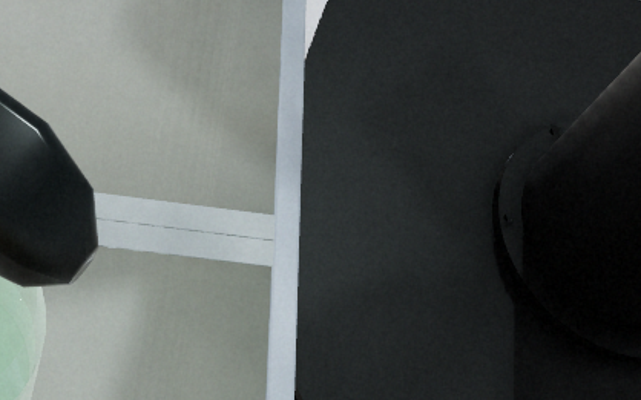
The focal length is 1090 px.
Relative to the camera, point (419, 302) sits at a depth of 76.7 cm.
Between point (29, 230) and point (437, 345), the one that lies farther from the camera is point (437, 345).
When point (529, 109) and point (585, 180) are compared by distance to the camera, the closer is point (585, 180).
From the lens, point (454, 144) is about 83.2 cm away.
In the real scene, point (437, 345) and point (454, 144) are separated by 16.0 cm, point to point.
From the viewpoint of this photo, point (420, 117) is 83.5 cm away.
